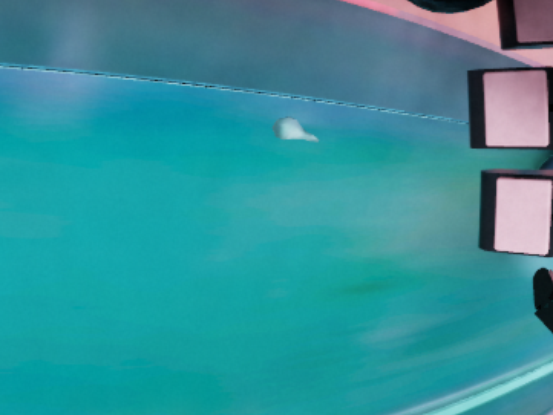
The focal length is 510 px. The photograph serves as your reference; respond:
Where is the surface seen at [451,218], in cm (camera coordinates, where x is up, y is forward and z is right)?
(-0.8, 31.3, 11.2)

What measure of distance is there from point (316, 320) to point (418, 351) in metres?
0.166

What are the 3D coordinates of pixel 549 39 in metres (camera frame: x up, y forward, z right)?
(0.053, 0.140, 0.087)

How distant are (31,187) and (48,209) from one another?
0.013 metres

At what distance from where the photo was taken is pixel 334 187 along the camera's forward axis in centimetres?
25.1

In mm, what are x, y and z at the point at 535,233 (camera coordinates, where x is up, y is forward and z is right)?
(-9, 142, 79)

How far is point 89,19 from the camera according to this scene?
5.98 inches

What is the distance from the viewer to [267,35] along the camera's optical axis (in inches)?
7.13

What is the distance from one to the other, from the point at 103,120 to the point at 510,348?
582 millimetres

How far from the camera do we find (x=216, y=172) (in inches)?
8.54

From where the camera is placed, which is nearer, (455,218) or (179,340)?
(179,340)

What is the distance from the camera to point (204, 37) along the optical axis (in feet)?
0.566

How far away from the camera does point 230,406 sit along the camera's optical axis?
380mm

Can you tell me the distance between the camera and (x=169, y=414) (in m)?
0.355

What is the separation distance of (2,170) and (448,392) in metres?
0.586

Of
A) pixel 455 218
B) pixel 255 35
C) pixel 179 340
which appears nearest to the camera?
pixel 255 35

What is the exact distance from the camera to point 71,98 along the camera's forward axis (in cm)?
16.9

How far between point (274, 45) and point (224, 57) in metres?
0.020

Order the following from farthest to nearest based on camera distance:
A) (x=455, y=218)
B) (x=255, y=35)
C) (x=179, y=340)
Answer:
(x=455, y=218) > (x=179, y=340) > (x=255, y=35)

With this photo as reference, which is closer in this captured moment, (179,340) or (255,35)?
(255,35)

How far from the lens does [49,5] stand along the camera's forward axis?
0.471 feet

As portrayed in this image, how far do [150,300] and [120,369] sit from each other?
2.70 inches

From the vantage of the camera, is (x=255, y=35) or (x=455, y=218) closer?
(x=255, y=35)
